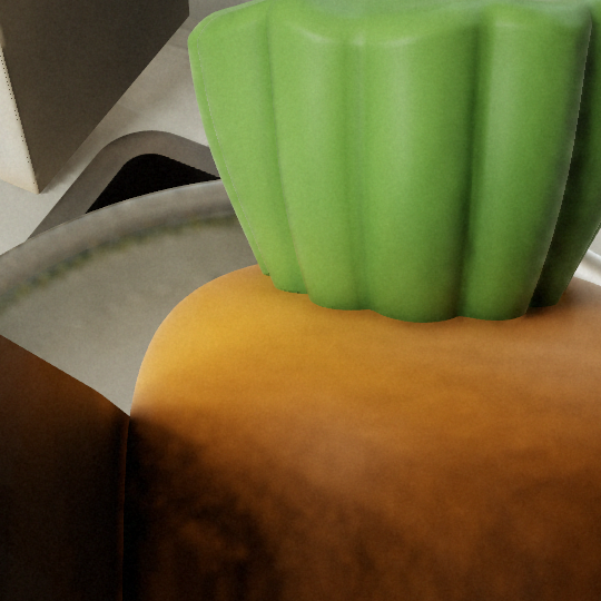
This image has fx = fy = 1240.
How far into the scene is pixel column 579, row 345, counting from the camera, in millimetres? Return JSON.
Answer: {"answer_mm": 67}
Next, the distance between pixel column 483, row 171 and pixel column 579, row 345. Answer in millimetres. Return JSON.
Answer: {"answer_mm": 11}
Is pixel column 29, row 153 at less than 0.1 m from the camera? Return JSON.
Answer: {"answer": false}
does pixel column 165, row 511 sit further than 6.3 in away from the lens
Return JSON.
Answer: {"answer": false}
